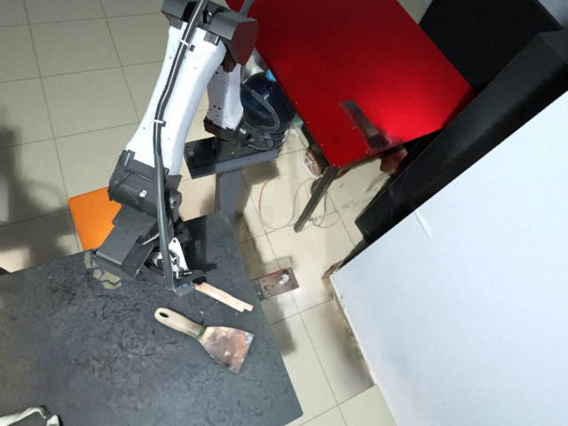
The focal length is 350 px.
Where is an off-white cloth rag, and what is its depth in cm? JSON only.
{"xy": [6, 420], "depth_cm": 56.9}
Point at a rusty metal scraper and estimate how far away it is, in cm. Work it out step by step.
Location: (236, 345)
Opposite edges: (155, 317), (246, 354)
Apparent size = √((246 - 155)² + (354 - 317)²) = 98 px
Real size ≈ 18.7 cm
Depth = focal length × real size / apparent size = 350 × 18.7 / 98 = 66.8 cm
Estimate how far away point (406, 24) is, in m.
1.627
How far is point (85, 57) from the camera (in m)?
1.962
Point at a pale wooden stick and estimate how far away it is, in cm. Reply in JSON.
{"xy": [231, 299], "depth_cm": 72.5}
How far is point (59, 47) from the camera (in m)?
1.954
